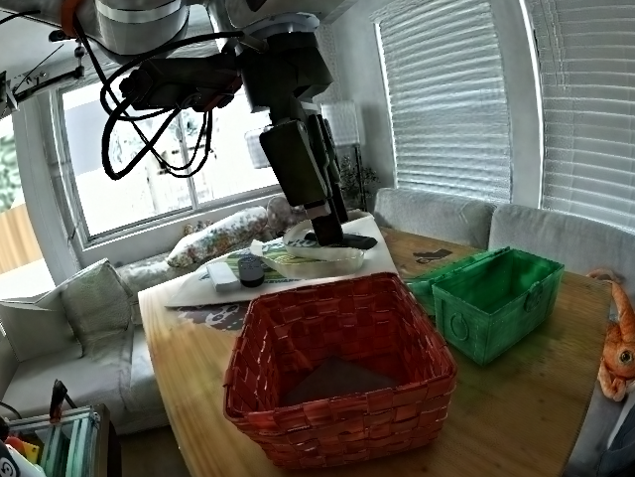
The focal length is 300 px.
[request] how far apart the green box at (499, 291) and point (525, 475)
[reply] 22.6 cm
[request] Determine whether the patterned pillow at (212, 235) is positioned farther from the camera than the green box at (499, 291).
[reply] Yes
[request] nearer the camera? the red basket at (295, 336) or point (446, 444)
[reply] Point (446, 444)
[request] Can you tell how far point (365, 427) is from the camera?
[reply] 14.1 cm
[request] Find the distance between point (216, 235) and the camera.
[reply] 170.2 cm
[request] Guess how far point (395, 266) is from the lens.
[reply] 45.0 cm
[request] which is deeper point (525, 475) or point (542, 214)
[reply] Point (542, 214)
